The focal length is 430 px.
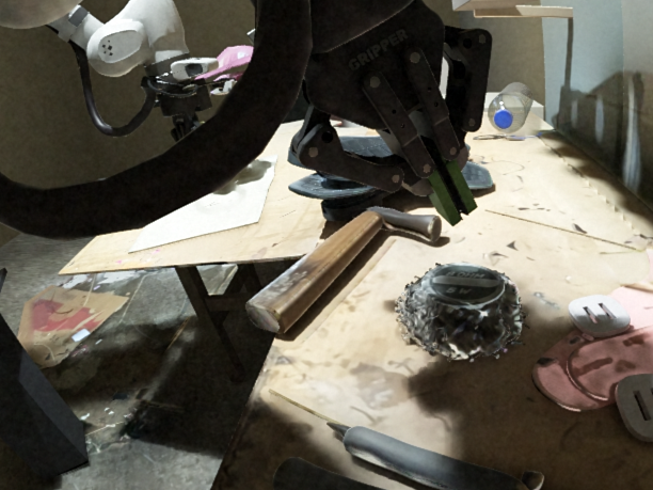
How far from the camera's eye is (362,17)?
0.533ft

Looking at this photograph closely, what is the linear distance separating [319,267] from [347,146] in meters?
0.192

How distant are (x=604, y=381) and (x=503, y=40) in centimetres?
145.9

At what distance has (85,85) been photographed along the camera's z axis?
731 millimetres

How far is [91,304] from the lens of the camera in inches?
58.67

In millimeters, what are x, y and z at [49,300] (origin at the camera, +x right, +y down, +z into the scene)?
(-1187, 235, 1567)

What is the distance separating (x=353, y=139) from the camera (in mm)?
497

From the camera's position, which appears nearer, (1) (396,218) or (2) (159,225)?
(1) (396,218)

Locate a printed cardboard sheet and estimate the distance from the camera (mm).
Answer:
(58,326), 1375 mm

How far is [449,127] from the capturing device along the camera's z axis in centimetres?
22.0

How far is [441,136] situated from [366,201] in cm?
25.2

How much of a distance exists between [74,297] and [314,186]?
1553 mm

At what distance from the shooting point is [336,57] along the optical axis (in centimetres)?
19.1

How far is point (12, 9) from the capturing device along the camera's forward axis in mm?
152

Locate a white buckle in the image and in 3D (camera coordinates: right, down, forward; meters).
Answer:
(624, 320), at (0.201, 0.050, 0.238)

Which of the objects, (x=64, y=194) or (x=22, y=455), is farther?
(x=22, y=455)

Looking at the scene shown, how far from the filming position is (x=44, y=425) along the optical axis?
727 millimetres

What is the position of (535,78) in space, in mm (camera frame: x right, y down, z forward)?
(571, -456, 1020)

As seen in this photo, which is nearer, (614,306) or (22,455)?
(614,306)
